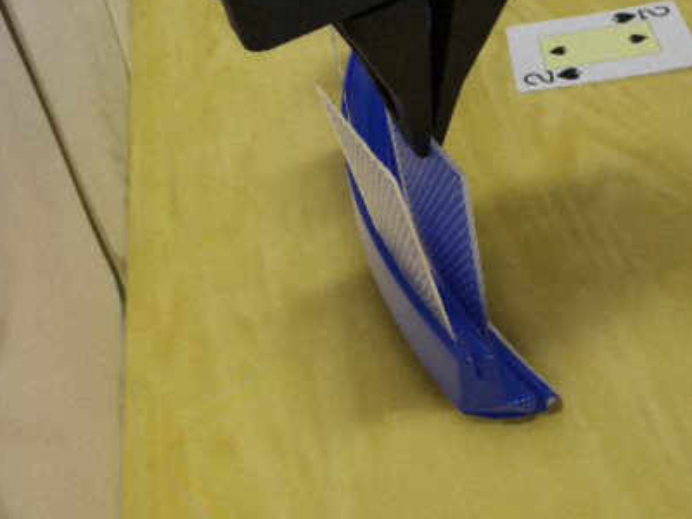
Distance between pixel (185, 68) and pixel (653, 431) please
[A] 163 mm
[B] 774 mm
[C] 355 mm
[D] 1689 mm
-> C
Let me know whether pixel (653, 431) is farther from the camera than 700 mm.
[A] Yes
[B] No
-> B
From where this photo was taken, how far away is pixel (566, 275)?
[A] 109 mm
[B] 64 mm
[C] 186 mm
[D] 318 mm
-> D
Looking at this photo, is pixel (627, 90) farther from the camera than pixel (426, 125)?
[A] No
[B] Yes
-> B
What's the distance between pixel (426, 125) and pixel (217, 224)?
[A] 177 mm
[B] 572 mm
[C] 318 mm
-> A
I want to know how far pixel (185, 68) is from the camera.
[A] 996 mm
[B] 243 mm
[C] 492 mm
-> C
